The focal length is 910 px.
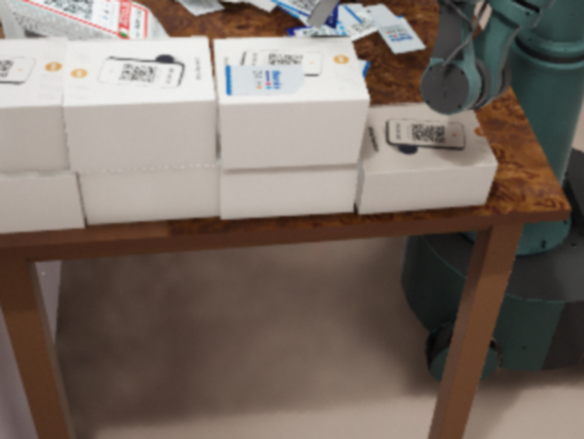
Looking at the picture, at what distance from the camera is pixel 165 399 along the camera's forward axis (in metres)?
1.797

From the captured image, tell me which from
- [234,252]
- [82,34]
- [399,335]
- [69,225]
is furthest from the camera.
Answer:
[234,252]

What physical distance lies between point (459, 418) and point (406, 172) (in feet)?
2.087

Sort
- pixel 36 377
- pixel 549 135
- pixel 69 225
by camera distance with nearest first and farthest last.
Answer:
pixel 69 225, pixel 36 377, pixel 549 135

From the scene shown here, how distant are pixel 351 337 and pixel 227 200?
912 mm

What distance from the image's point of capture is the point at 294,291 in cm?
200.2

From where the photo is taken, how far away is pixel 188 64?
3.336 feet

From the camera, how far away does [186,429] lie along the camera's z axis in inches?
68.94

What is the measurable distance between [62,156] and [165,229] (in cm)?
14.9

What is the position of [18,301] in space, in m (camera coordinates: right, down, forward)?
(-0.352, 0.105, 1.191)

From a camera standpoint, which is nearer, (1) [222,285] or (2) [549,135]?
(2) [549,135]

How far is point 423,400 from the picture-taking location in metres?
1.809

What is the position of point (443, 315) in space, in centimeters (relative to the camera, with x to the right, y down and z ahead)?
(29.9, 19.0, 178.8)

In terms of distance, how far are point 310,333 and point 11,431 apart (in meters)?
0.690

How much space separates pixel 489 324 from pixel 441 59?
544mm

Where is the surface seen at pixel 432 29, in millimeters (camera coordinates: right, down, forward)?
(221, -299, 1406)

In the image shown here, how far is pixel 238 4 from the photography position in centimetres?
143.7

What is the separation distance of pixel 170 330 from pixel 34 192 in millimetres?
930

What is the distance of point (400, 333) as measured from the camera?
1.927 m

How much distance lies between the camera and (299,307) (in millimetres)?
1971

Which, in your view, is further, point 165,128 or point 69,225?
point 69,225

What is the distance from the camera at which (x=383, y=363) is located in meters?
1.870
